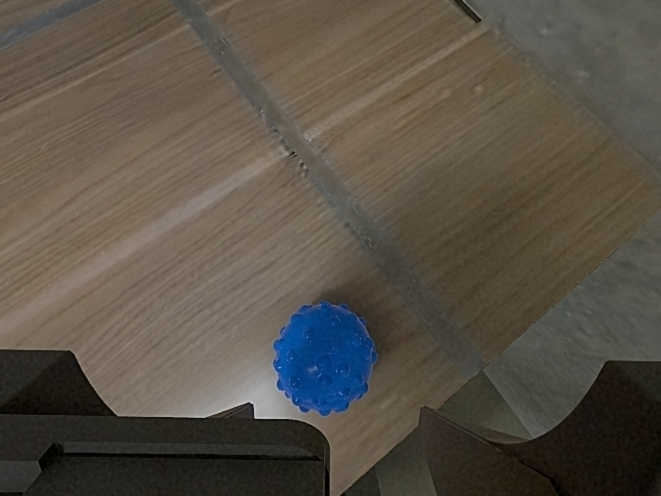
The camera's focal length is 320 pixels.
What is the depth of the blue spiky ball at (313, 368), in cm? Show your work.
Real size ≈ 6.1 cm
Edge pixels: (286, 396), (363, 319)
Apparent size = √((363 - 286)² + (396 - 319)²) = 109 px
Distance = focal length × real size / apparent size = 320 × 6.1 / 109 = 17.9 cm
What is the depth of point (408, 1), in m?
0.324
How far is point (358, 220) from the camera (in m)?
0.251
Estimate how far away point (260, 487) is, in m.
0.032
